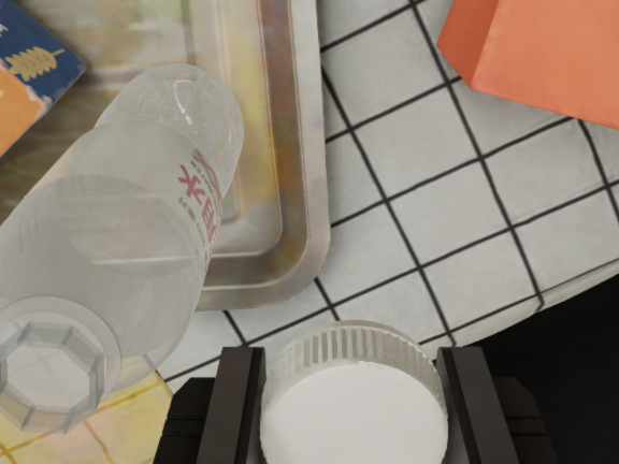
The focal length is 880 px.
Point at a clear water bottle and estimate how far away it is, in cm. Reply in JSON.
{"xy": [60, 262], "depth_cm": 20.1}
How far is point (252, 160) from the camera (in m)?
0.392
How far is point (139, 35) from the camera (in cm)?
37.1
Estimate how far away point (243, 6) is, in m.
0.367
